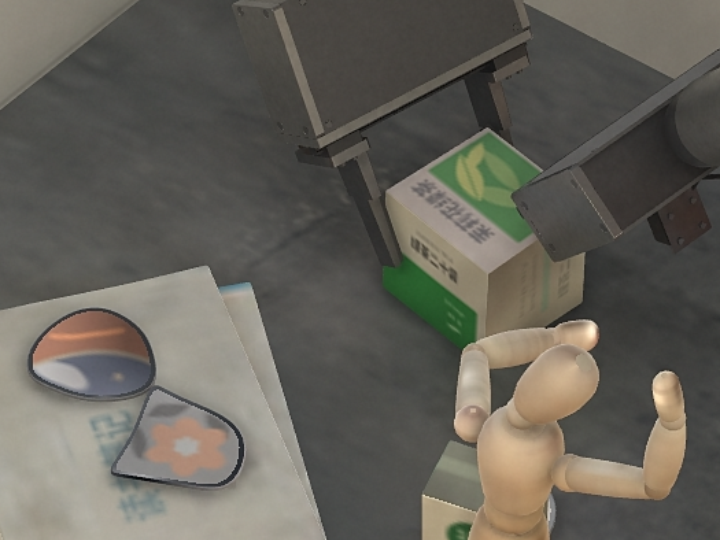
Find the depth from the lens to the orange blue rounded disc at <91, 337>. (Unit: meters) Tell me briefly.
It's roughly 1.96 m from the lens.
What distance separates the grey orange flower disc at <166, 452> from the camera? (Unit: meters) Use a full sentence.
The camera is 1.91 m from the grey orange flower disc at <166, 452>.
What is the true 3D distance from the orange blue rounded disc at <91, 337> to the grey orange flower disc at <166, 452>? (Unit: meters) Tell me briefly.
0.09 m or so.
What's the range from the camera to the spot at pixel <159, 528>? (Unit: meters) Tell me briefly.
Maybe 1.88 m.
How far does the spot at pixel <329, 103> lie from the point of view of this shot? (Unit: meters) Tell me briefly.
Looks like 2.02 m.
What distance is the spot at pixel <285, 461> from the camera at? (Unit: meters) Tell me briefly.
The camera is 1.91 m from the spot at pixel <285, 461>.
